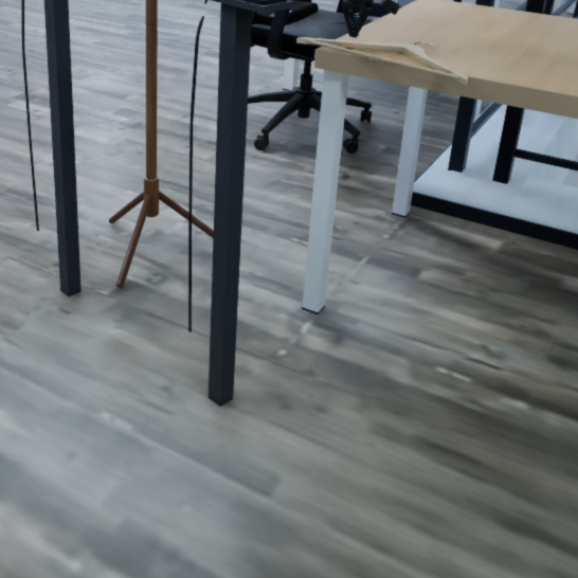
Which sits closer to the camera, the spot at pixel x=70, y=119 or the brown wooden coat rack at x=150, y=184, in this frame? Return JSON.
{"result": "spot at pixel x=70, y=119"}
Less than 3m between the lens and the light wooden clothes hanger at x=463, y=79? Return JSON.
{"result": true}
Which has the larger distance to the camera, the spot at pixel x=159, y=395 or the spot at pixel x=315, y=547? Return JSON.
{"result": "spot at pixel x=159, y=395"}
